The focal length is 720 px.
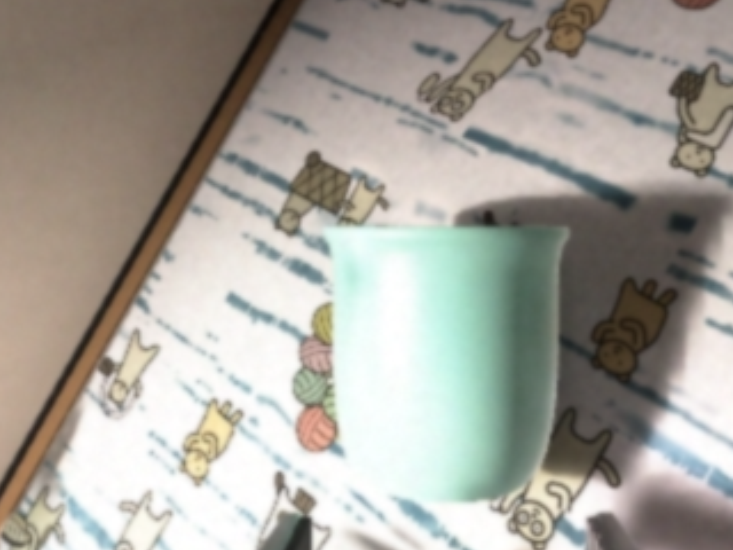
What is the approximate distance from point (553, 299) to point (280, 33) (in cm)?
24.6

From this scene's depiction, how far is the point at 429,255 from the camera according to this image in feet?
0.705

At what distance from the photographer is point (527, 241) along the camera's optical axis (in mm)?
217

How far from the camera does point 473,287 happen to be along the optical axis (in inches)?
8.48

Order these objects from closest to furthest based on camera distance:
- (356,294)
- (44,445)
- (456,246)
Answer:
1. (456,246)
2. (356,294)
3. (44,445)

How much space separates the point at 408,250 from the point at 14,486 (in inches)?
12.24

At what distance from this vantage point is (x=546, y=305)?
0.754ft

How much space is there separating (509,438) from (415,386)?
35mm

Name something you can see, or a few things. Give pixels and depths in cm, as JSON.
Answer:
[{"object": "green mug", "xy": [413, 347], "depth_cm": 21.9}]

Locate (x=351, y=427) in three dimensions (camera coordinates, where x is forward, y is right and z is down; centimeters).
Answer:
(24.0, -0.5, 5.1)

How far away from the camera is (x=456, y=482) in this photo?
0.223 m

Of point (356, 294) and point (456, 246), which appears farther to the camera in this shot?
point (356, 294)

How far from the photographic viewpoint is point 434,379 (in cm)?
21.8

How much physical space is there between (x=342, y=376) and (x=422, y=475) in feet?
0.139

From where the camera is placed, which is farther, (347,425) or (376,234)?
(347,425)

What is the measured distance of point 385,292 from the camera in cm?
22.3

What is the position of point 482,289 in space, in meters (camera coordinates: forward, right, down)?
(0.216, 0.035, 0.005)

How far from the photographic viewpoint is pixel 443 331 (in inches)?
8.52
